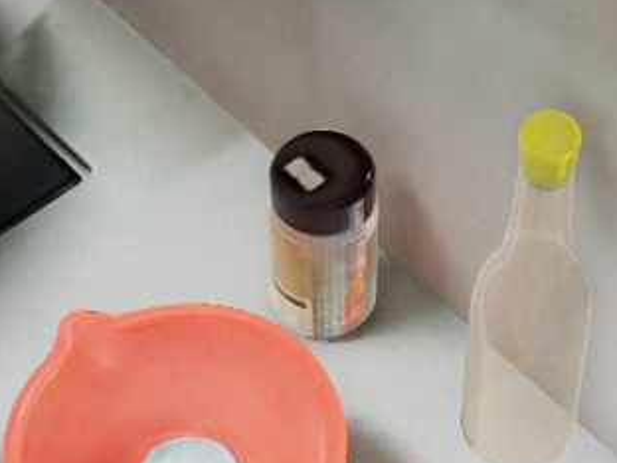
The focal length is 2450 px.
In this picture, how far from the camera is the spice jar @ (317, 279)?
1) 2.1 feet 2) 4.3 feet 3) 0.5 feet 4) 1.0 feet

2

So how far away from us is the translucent bottle @ (519, 378) in this picture?
1) 1.8 feet 2) 4.0 feet 3) 0.8 feet 4) 0.4 feet

2

How far from the camera would you say the point at (76, 341) is?
1) 4.1 feet 2) 6.2 feet

1

What's the camera's distance to the point at (115, 414)?
1) 4.2 feet 2) 2.4 feet

1

What's the camera's distance to the point at (4, 361)?
1) 8.6 feet 2) 4.4 feet

2

Checking: how far is the point at (447, 323) from my camera right now?
1) 7.1 feet 2) 4.5 feet

2

Please give distance of the point at (115, 414) from the translucent bottle @ (519, 378).
1) 0.3 feet 2) 0.7 feet 3) 0.1 feet 4) 1.6 feet

2

What's the length of the vector from the point at (76, 341) to the spice jar @ (317, 279)?
1) 2.9 feet 2) 0.8 feet 3) 0.5 feet 4) 1.6 feet

3

